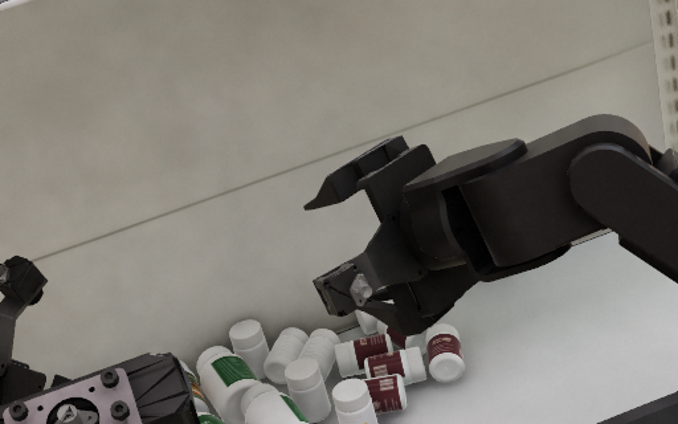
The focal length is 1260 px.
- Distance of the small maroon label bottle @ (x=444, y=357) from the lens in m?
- ~1.16 meters
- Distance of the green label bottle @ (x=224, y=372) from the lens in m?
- ~1.18 meters
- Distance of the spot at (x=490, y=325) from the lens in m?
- ~1.24 meters
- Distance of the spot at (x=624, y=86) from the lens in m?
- ~1.27 meters
